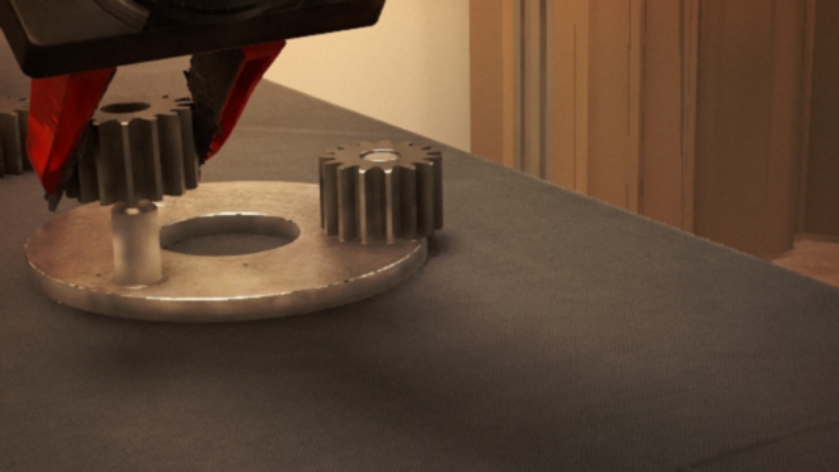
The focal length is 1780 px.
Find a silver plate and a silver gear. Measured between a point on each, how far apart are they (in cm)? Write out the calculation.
Silver plate: at (121, 269), depth ≈ 56.2 cm
Silver gear: at (379, 188), depth ≈ 59.9 cm
Offset across the image ≈ 8.5 cm
Depth offset = 59.9 - 56.2 = 3.7 cm
Straight-line distance = √(offset across the image² + depth offset²) = √(8.5² + 3.7²) = 9.3 cm
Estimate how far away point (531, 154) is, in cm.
175.0
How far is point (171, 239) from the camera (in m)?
0.630
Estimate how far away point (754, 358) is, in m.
0.515
